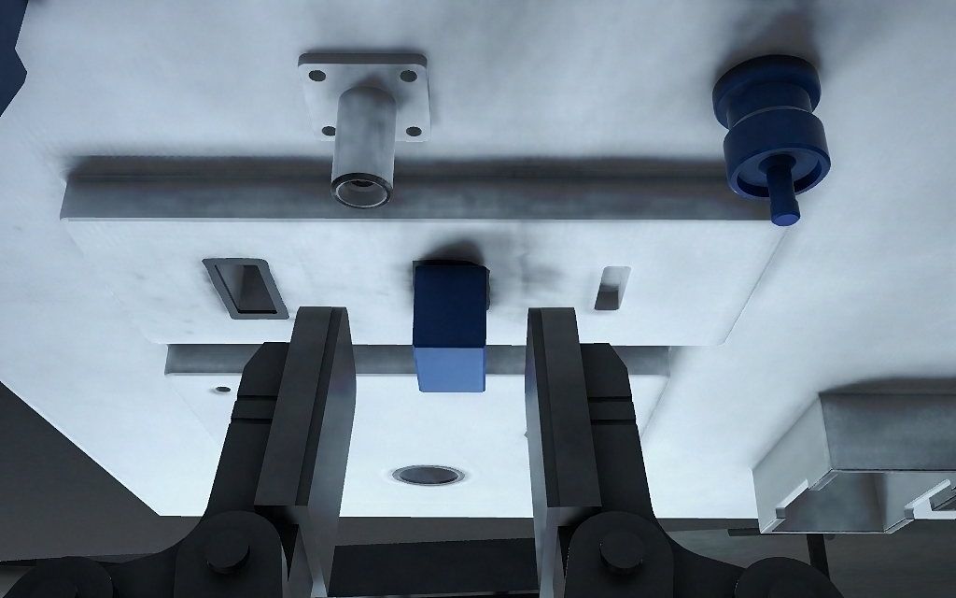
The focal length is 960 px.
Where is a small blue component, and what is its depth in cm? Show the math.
Position in the image: (790, 150)
Opposite edges: (761, 55), (785, 225)
Size in pixels = sqrt((785 - 761)^2 + (225 - 55)^2) = 172 px
Actual size ≈ 2.3 cm
Depth = focal length * actual size / size in pixels = 960 * 2.3 / 172 = 12.8 cm
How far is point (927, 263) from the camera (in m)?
0.180
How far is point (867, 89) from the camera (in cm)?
13.5
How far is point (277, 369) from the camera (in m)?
0.138
